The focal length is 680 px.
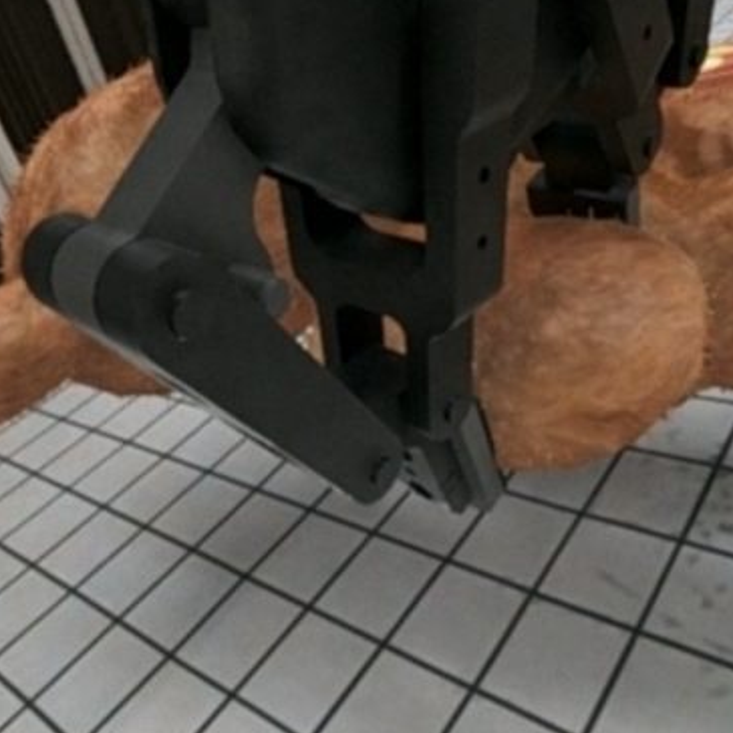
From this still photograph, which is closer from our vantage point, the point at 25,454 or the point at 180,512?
the point at 180,512

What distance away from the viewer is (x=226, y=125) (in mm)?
76

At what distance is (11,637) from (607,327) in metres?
0.294

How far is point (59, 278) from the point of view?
0.239 feet

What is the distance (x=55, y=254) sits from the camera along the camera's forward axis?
74 mm

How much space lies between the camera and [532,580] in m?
0.262

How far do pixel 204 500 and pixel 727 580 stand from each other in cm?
23.9

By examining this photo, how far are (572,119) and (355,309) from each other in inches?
2.46

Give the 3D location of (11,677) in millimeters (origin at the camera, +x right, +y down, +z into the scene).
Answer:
(-155, 135, 270)

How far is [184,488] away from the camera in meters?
0.362

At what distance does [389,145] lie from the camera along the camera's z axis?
0.285 feet

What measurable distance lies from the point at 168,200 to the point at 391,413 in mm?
54

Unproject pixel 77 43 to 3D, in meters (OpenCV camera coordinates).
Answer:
(-0.516, -0.563, 1.260)

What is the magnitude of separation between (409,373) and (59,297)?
0.183ft

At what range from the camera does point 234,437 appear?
1.294 ft

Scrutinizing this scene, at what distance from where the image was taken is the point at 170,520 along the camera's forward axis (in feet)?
1.117

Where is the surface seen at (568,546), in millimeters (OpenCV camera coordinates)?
(81, 74, 274)

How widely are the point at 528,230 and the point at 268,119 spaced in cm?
9.1

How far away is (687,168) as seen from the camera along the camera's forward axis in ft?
0.785
